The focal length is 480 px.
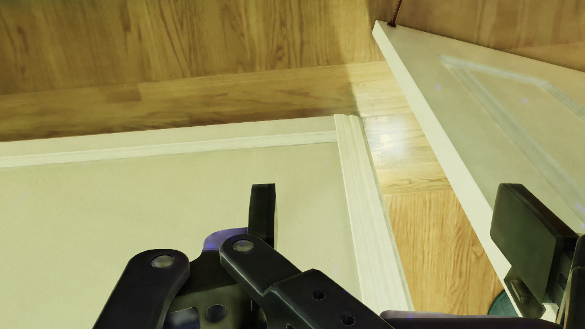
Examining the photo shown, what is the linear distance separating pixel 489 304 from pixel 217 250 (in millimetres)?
1746

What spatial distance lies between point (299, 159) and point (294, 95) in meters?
0.230

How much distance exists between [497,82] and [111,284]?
791 mm

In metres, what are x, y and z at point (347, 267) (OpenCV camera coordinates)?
(0.091, 0.171, 0.796)

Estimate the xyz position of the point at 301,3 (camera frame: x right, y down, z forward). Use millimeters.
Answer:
(21, -391, 1163)

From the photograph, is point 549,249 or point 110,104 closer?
point 549,249

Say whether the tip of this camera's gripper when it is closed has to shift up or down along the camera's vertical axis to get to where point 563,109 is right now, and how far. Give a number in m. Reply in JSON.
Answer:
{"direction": "up", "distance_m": 0.109}

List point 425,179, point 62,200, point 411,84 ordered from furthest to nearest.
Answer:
point 425,179 → point 62,200 → point 411,84

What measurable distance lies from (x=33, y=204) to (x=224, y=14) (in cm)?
62.4

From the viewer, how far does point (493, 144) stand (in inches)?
24.42

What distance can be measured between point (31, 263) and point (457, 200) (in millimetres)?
1129

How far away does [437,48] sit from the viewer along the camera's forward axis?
1045mm

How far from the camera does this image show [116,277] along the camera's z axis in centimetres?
83.0

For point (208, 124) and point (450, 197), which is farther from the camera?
point (450, 197)

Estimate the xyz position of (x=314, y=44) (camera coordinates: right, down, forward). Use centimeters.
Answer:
(5.6, -30.3, 121.3)

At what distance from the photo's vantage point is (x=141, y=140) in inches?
50.34

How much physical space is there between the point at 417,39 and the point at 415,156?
15.50 inches

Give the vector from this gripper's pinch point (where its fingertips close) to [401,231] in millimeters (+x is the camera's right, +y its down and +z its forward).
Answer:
(310, 198, 1332)

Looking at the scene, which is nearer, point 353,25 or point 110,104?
point 353,25

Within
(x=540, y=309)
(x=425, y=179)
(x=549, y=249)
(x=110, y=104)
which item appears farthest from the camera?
(x=425, y=179)

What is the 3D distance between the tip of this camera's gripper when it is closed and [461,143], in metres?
0.464

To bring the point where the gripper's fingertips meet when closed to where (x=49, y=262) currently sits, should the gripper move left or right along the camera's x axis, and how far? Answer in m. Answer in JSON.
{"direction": "left", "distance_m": 0.480}

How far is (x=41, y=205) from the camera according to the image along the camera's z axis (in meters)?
1.062

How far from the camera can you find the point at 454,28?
46.85 inches

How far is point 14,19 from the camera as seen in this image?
119.0 cm

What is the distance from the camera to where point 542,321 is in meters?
0.096

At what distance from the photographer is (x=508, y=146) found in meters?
0.626
